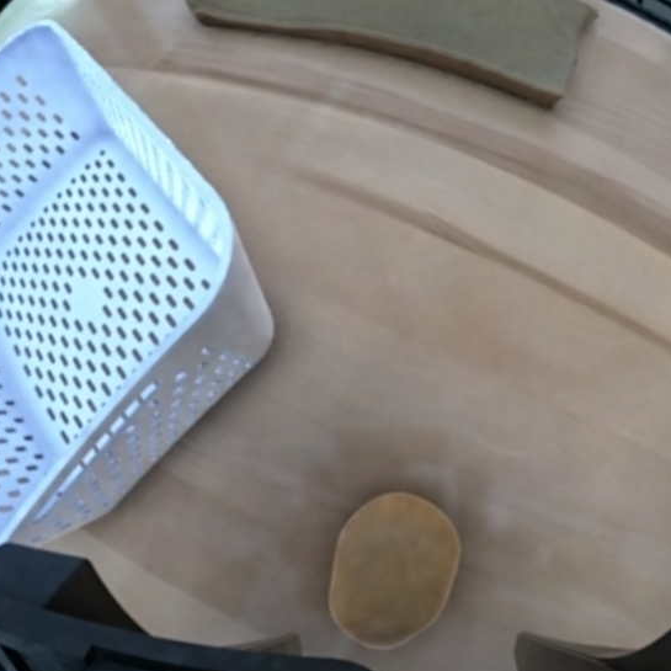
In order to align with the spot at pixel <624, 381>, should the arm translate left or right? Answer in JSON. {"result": "right"}
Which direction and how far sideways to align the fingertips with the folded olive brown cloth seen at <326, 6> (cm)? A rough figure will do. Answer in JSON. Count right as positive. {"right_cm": -5}
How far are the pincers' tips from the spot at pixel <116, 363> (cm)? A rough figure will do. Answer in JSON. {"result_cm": 17}
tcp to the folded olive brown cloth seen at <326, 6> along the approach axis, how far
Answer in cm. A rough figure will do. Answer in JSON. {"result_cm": 15}
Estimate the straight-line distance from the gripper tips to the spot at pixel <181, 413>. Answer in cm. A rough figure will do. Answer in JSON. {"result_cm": 11}
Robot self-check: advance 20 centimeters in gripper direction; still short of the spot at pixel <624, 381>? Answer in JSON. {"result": false}
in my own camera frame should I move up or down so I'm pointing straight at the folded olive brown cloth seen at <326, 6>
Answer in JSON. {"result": "up"}
